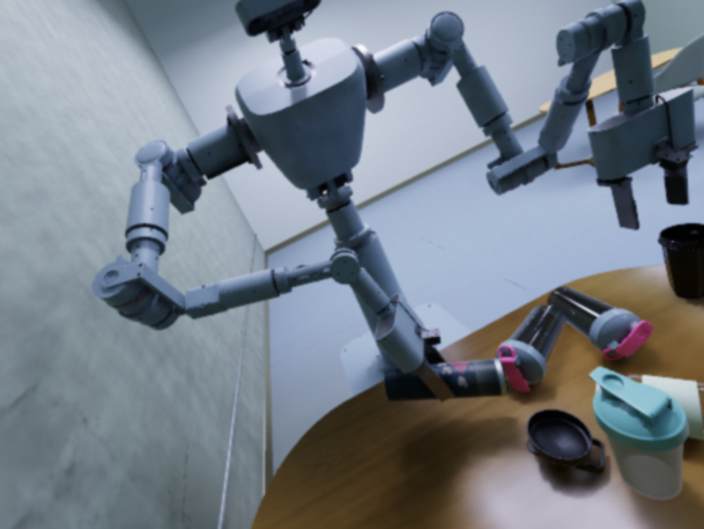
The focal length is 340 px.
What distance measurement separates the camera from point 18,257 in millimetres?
743

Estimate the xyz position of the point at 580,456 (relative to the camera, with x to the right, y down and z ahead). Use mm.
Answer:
(338, 285, 546)

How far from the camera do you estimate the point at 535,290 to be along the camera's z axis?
1934 millimetres

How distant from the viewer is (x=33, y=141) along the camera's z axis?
3.185 ft

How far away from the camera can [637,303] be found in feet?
2.665

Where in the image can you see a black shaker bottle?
(701,264)

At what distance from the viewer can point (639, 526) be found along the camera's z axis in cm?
49.4

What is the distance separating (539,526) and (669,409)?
0.247 m

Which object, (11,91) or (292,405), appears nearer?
(11,91)

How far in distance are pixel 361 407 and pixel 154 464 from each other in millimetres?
562

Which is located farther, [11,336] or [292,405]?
[292,405]

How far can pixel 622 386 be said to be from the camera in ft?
1.610

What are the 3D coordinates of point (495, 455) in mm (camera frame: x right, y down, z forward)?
(252, 338, 643)

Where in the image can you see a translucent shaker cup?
(658, 466)

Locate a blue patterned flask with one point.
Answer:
(480, 376)

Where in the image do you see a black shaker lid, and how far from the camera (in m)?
(566,429), 0.610 m

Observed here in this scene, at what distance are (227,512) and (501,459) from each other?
92.9 centimetres

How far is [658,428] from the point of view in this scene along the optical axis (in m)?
0.449

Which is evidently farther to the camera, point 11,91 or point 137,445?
point 11,91

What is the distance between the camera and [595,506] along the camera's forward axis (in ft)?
1.737

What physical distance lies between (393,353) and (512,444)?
27.8 cm

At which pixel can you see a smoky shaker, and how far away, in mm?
(570, 305), 783 mm
